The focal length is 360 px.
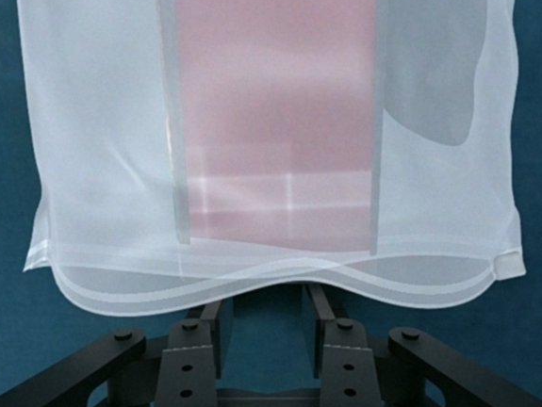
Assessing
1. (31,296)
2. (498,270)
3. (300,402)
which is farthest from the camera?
(31,296)

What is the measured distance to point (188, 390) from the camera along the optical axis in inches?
2.85

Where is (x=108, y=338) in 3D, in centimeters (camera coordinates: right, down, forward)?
(-4.6, 3.9, 10.2)

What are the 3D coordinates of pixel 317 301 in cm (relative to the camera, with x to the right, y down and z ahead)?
(1.7, 3.6, 13.2)

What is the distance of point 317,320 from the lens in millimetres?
118

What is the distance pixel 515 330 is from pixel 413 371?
10.0cm

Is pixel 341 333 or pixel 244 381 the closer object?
pixel 341 333

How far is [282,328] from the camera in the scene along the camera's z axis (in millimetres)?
165

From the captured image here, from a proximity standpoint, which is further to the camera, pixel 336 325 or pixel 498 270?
pixel 498 270

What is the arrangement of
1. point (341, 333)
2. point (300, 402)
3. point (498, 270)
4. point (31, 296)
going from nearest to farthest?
1. point (300, 402)
2. point (341, 333)
3. point (498, 270)
4. point (31, 296)

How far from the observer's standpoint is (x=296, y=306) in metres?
0.163

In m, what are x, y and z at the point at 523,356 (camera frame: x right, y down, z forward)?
(0.121, 0.073, 0.168)

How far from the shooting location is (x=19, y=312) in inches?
6.39

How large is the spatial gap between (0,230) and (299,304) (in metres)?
0.133

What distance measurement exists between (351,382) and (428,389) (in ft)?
0.407

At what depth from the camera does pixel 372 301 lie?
16.3cm

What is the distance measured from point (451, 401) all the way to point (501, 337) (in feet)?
0.348

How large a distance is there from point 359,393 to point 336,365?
0.010 metres

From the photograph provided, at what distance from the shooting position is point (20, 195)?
15.5cm

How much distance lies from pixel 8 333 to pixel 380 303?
0.560 ft

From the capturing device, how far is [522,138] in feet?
0.501

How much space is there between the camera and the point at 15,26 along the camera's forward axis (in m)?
0.145

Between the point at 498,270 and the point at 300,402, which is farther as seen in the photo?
the point at 498,270
